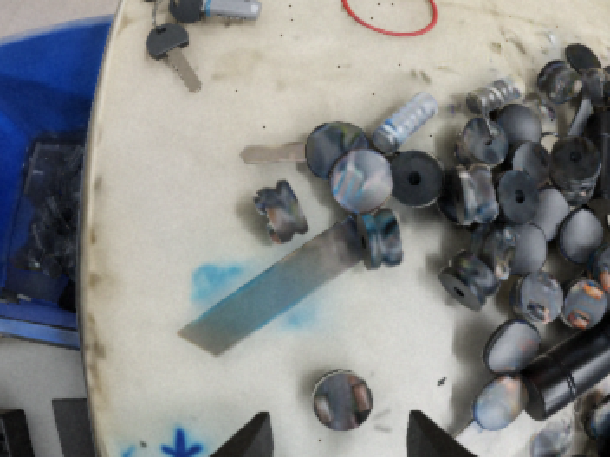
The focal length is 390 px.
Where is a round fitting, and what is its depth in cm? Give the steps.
Location: (335, 392)
Opposite edges: (312, 399), (372, 399)
Size in the image = 372 - 312 = 60 px
Actual size ≈ 2.0 cm
Depth = focal length * actual size / size in the image = 390 * 2.0 / 60 = 13.0 cm
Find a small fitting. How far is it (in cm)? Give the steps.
Location: (421, 167)
Opposite edges: (417, 148), (421, 205)
Size in the image = sqrt((421 - 417)^2 + (205 - 148)^2) = 57 px
Actual size ≈ 2.0 cm
Depth = focal length * actual size / size in the image = 390 * 2.0 / 57 = 13.7 cm
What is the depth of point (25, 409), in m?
0.610
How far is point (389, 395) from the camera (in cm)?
13.7
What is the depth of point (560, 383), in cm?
11.9
